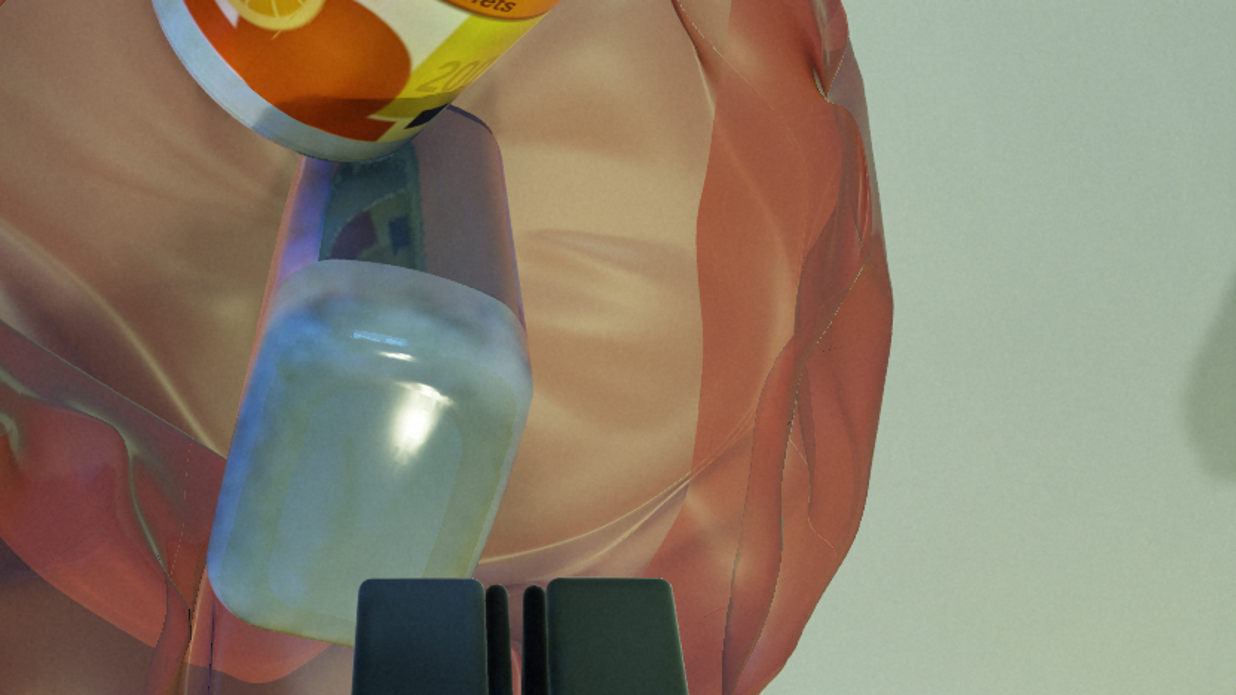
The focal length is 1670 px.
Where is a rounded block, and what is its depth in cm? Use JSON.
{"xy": [394, 361], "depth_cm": 23.5}
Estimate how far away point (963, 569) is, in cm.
37.7
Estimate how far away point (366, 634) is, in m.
0.078
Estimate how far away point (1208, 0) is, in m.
0.308
